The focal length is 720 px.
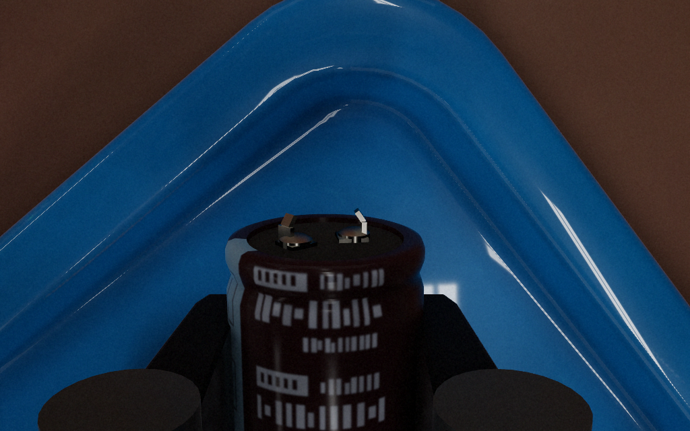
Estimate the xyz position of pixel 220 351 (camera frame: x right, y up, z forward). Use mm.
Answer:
(-18, -20, 104)

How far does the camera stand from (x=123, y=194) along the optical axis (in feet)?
0.55

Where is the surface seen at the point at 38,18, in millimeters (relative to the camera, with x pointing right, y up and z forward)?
(-83, 53, 194)

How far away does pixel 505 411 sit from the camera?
0.262ft

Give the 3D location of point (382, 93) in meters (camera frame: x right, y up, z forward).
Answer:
(0.010, 0.031, 0.184)

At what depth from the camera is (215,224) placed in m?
0.20

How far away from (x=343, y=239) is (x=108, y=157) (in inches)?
2.98

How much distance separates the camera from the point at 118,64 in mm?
196

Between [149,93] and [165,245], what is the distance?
4.3cm

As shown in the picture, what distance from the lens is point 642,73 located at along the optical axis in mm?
197

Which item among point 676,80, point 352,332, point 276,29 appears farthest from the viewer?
point 676,80

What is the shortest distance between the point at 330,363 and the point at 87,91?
130 millimetres

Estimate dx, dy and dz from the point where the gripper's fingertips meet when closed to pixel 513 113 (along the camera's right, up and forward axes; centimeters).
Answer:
(4.1, 4.7, 3.4)

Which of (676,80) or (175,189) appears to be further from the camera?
(676,80)

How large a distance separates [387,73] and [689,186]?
101mm

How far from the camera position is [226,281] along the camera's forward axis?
0.21 meters

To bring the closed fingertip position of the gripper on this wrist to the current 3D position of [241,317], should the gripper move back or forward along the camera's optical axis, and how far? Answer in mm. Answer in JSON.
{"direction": "back", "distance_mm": 21}

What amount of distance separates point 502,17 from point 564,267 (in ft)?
0.23

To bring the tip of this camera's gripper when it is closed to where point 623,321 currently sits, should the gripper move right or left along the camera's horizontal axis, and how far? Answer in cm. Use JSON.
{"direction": "right", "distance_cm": 7.1}

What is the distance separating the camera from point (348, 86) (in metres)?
0.18

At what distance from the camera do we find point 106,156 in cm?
16.5

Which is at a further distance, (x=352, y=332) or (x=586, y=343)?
(x=586, y=343)

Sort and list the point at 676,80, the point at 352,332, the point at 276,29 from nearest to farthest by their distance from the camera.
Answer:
1. the point at 352,332
2. the point at 276,29
3. the point at 676,80

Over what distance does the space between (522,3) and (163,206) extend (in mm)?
108

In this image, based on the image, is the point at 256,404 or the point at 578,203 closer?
the point at 256,404

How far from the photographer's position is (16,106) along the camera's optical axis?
19.9cm

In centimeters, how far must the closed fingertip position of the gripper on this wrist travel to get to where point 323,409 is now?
2.4
